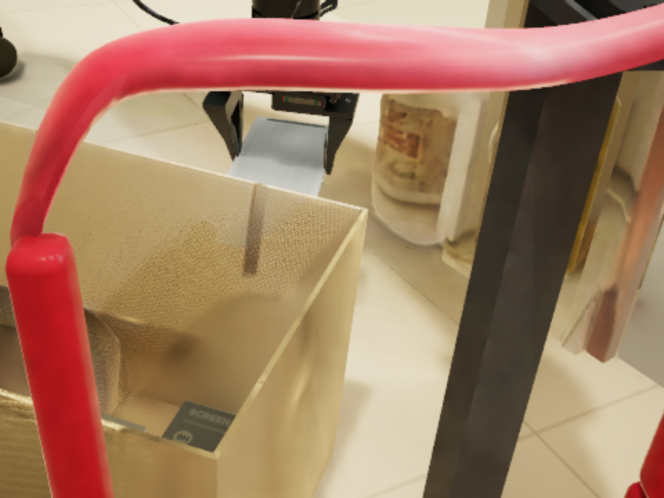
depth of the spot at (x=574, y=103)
488 millimetres.
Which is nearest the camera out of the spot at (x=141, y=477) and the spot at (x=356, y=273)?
The spot at (x=141, y=477).
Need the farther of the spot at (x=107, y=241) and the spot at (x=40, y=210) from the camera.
The spot at (x=107, y=241).
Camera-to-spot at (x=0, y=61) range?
1378 millimetres.
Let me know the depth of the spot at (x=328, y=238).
701 millimetres.
